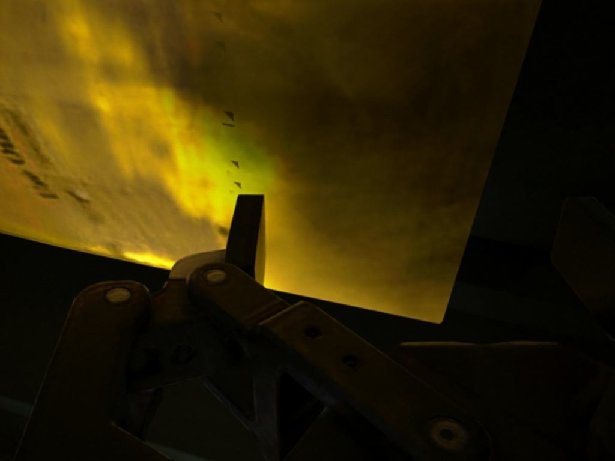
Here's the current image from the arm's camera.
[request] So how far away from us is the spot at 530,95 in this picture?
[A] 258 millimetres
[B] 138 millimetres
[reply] A
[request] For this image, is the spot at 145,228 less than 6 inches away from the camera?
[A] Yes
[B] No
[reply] B
